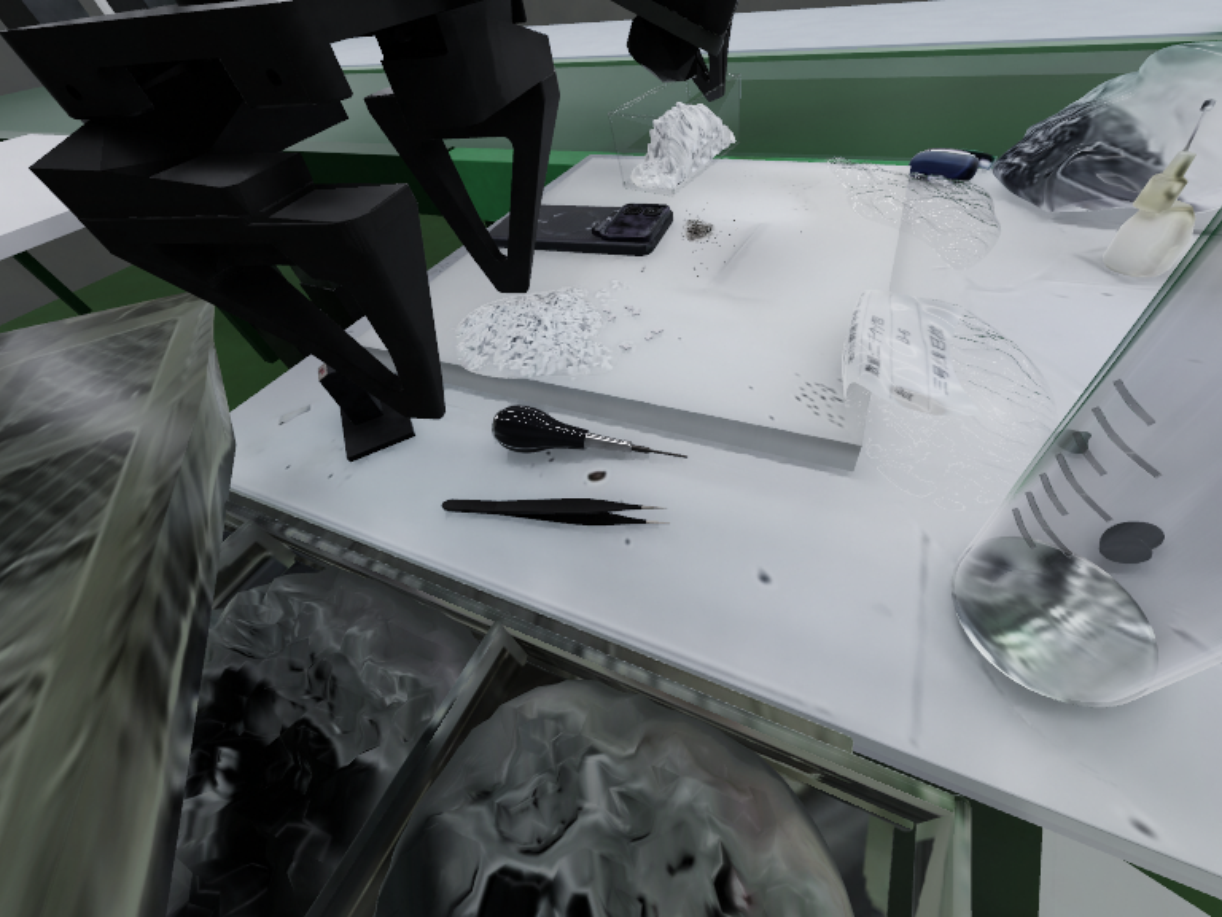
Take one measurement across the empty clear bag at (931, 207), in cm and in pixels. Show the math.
Real span ≈ 16.1 cm
Opposite edges: (843, 157), (995, 244)
Span in the image = √((995 - 843)² + (244 - 157)²) = 175 px
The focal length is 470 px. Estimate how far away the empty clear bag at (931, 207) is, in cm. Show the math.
Distance from the camera = focal length · real span / span in the image = 470 · 16.1 / 175 = 43.2 cm
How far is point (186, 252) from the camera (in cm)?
10.5
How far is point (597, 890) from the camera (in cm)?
10.5
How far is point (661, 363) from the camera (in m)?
0.30
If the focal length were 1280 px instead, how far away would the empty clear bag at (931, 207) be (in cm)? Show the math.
Distance from the camera = focal length · real span / span in the image = 1280 · 16.1 / 175 = 117.8 cm
